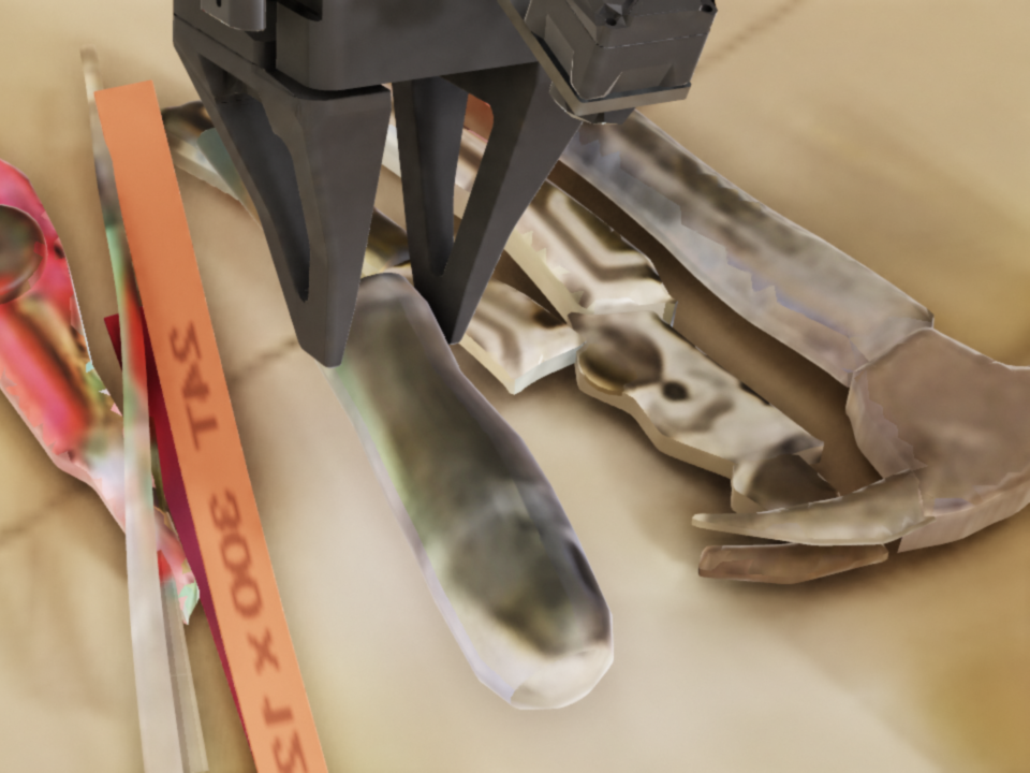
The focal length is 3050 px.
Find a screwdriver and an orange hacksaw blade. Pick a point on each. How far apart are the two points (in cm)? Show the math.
Screwdriver: pixel (530, 652), depth ≈ 63.3 cm
Orange hacksaw blade: pixel (255, 684), depth ≈ 67.8 cm
Difference in the image plane ≈ 5.9 cm
Depth difference = 67.8 − 63.3 = 4.5 cm
Distance = √(difference in the image plane² + depth difference²) = √(5.9² + 4.5²) = 7.4 cm
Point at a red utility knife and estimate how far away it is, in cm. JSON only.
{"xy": [17, 337], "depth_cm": 72.6}
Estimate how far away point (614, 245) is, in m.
0.73
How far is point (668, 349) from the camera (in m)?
0.72
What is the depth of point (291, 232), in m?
0.67
